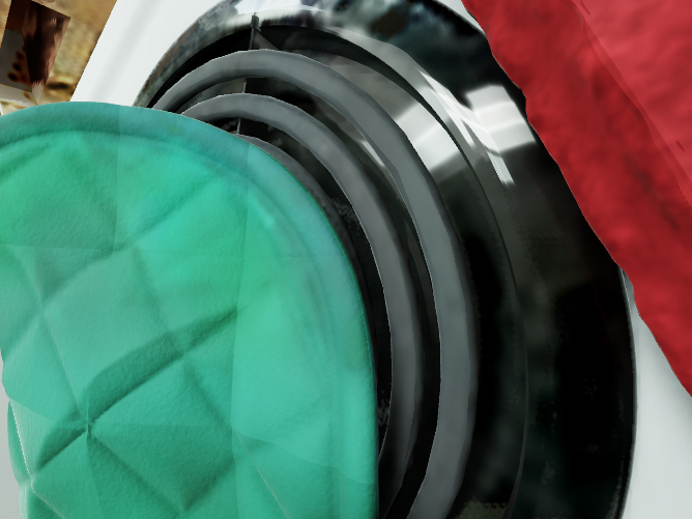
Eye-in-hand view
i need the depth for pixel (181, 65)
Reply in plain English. In camera coordinates, pixel (181, 65) has a depth of 14.6 cm.
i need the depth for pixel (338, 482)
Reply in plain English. In camera coordinates, pixel (338, 482) has a depth of 8.0 cm.
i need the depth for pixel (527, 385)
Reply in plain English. In camera coordinates, pixel (527, 385) has a depth of 7.7 cm.
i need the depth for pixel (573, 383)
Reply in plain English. In camera coordinates, pixel (573, 383) has a depth of 7.2 cm.
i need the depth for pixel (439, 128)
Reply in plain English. In camera coordinates, pixel (439, 128) has a depth of 10.0 cm.
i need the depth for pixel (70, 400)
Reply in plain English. In camera coordinates, pixel (70, 400) has a depth of 9.5 cm.
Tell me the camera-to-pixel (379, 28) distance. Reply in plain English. From where the picture was taken, pixel (379, 28) is about 9.7 cm away.
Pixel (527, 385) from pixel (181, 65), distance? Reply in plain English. Pixel (527, 385) and pixel (181, 65) are 15.7 cm apart.
